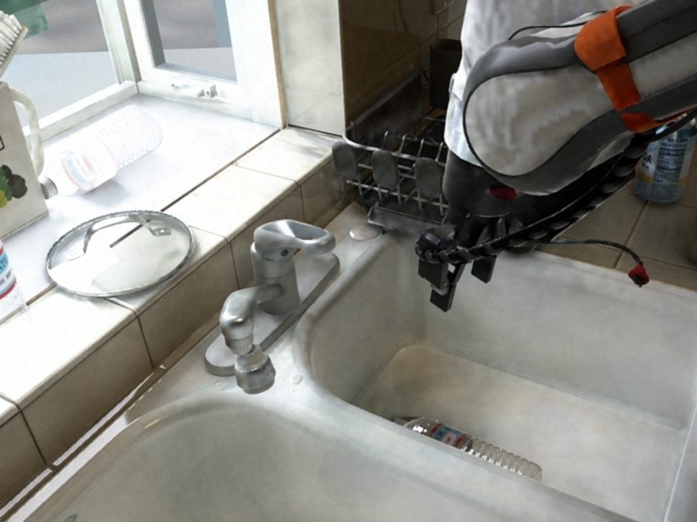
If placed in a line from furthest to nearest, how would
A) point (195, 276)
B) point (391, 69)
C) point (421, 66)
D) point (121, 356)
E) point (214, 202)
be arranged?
point (421, 66) > point (391, 69) > point (214, 202) > point (195, 276) > point (121, 356)

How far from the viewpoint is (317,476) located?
2.632 feet

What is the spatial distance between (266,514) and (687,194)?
0.75m

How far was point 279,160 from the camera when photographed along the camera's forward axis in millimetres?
1035

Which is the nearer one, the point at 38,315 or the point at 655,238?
the point at 38,315

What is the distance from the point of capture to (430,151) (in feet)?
3.92

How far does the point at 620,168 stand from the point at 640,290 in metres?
0.48

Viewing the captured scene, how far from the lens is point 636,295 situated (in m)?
0.90

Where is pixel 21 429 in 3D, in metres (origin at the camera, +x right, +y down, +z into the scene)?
(-0.306, 0.157, 0.678)

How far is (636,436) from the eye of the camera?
956 mm

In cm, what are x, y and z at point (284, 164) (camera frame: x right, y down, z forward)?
(-9.1, -13.6, 102.3)

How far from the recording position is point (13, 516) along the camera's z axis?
0.67 metres

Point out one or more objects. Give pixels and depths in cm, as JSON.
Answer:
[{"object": "glass pot lid", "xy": [78, 263], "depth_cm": 81.5}, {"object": "faucet spout", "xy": [258, 379], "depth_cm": 61.7}, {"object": "dish rack", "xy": [383, 115], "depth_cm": 112.0}, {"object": "clear bottle", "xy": [99, 162], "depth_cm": 95.5}]

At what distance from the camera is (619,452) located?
937 mm

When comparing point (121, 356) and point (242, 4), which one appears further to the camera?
point (242, 4)

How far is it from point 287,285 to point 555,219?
0.40 m

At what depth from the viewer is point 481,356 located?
1079 millimetres

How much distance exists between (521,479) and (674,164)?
55.2 cm
